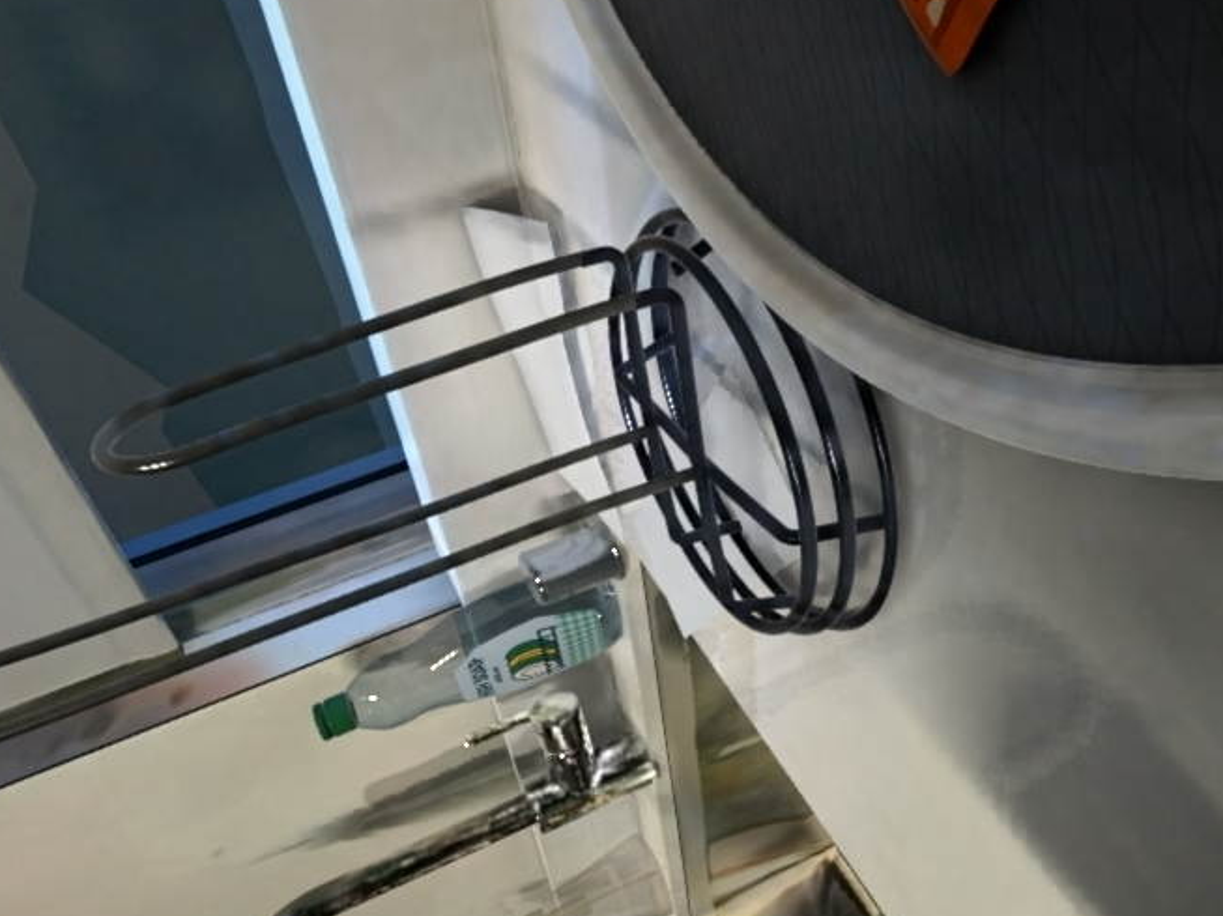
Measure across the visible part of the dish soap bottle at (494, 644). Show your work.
Actual size ≈ 20.2 cm
Edges: (347, 703), (617, 595)
Size in pixels = √((617 − 347)² + (703 − 595)²) = 291 px
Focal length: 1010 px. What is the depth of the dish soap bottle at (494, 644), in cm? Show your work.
Distance from the camera = focal length × actual size / size in pixels = 1010 × 20.2 / 291 = 70.1 cm
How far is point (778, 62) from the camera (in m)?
0.247
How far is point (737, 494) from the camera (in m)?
0.337
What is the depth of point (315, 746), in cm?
79.4
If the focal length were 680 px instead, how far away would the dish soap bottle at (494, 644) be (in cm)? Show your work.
Distance from the camera = focal length × actual size / size in pixels = 680 × 20.2 / 291 = 47.2 cm
